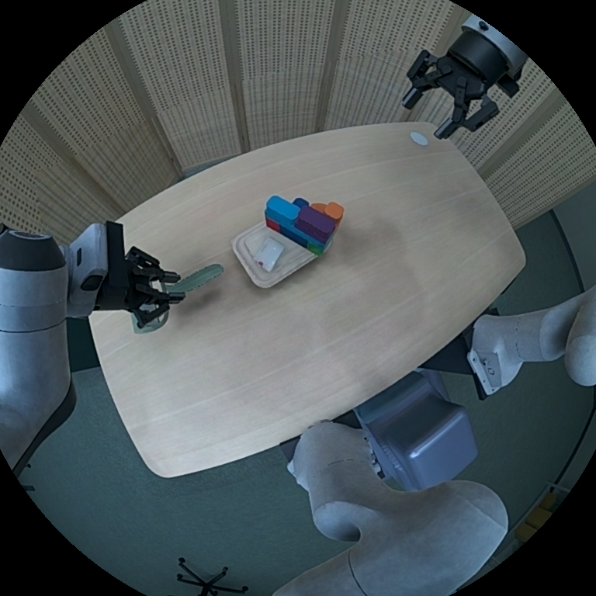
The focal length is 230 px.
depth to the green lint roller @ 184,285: 38.8cm
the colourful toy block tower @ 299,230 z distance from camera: 38.3cm
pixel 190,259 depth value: 48.2cm
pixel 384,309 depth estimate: 48.3cm
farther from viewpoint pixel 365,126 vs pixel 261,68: pixel 261,68
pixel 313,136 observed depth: 57.3cm
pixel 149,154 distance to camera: 92.6cm
